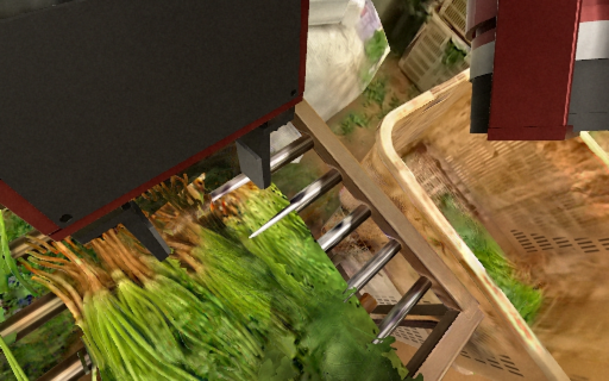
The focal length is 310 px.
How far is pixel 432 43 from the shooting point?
1.460m

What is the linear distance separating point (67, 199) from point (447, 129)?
0.997 metres

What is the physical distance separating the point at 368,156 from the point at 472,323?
37.8 cm

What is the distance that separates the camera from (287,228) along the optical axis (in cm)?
35.8

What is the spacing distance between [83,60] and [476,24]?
20.2 centimetres

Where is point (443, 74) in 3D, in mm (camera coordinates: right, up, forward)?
(689, 577, 1521)

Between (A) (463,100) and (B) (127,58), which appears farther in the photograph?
(A) (463,100)

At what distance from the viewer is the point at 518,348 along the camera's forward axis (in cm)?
54.7

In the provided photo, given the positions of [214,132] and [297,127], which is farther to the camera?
[297,127]

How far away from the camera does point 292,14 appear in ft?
0.480

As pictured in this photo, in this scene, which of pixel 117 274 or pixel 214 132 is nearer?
pixel 214 132

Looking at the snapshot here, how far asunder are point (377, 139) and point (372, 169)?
3.63 inches

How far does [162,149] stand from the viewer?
0.141 meters

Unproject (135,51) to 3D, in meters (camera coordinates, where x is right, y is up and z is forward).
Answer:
(-0.059, 0.048, 0.107)

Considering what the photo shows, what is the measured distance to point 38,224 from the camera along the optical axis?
0.121 m

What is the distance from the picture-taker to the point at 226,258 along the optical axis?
296 mm

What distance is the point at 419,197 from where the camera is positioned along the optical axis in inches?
21.05
